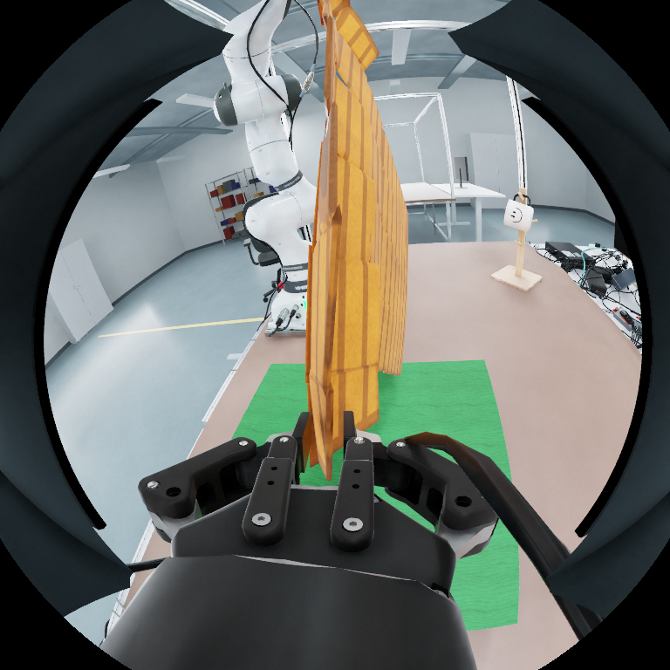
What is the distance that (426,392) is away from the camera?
17.65 inches

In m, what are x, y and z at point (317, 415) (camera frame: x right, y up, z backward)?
(-0.012, -0.052, -0.169)

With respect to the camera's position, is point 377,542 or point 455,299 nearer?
point 377,542

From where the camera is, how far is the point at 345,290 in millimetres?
197

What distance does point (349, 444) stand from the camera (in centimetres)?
11.4

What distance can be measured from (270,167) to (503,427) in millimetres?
781

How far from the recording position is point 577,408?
1.272 ft

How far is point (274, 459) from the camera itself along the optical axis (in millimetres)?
94

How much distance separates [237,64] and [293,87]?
14.5 cm

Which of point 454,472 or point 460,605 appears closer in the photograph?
point 454,472

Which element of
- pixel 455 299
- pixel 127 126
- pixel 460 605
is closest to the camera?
pixel 127 126

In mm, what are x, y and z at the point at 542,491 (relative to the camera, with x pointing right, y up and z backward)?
(339, -256, -297)

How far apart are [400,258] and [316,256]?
275mm

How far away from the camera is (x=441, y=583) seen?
42 mm

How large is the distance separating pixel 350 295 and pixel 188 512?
0.171m

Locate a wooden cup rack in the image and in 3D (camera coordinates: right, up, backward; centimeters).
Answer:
(523, 283), at (68.0, 18.8, -80.1)

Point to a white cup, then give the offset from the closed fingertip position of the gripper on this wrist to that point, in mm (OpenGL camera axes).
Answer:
[523,215], offset (595, 434, -483)

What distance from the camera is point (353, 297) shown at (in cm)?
20.3

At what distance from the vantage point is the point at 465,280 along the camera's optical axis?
907 mm
